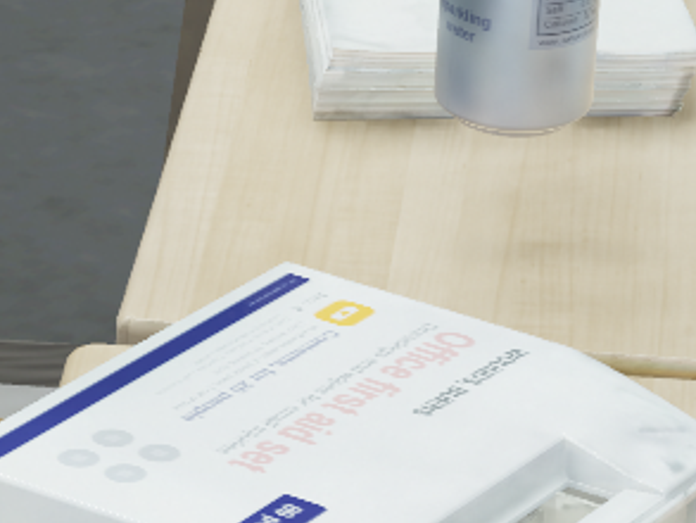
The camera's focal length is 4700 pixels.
Quick one: depth of point (492,179), in meters? A rough figure will do. Answer: Estimated at 2.0 meters.
From this vantage point, how far off is the silver drink can @ (523,79), in meters? A rough figure will do. Answer: Close to 1.9 meters.
Give me the direct distance from point (252,150) to the silver drink can @ (523,79). Report lengths in meters. A rough figure will do. Answer: Close to 0.2 meters.
What's the depth to point (252,150), in meters? A rough figure will do. Answer: Somewhere near 2.1 meters.
camera to point (200,272) distance pls
Report lengths in meters. A rough figure will do. Answer: 2.0 meters.
Between point (400,17) and point (255,448), what's closest to the camera? Answer: The nearer one is point (255,448).
Give me the depth of point (345,208). Report lengths in meters. A rough figure will do. Answer: Looks like 2.0 meters.
